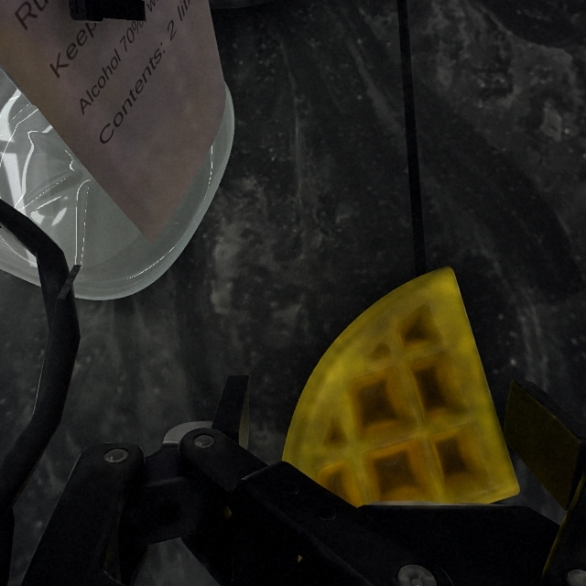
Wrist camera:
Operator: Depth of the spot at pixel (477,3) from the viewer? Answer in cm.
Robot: 23.3 centimetres, roughly.
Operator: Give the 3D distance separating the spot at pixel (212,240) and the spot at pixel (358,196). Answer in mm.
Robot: Estimated: 67 millimetres.
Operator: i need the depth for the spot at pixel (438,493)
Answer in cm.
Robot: I'd estimate 14.8 centimetres.
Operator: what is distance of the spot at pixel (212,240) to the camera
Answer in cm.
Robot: Somewhere near 20.5 centimetres.
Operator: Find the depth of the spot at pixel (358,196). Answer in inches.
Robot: The camera is 8.3 inches from the spot at pixel (358,196).
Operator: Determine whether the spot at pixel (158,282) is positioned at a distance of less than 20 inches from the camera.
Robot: Yes
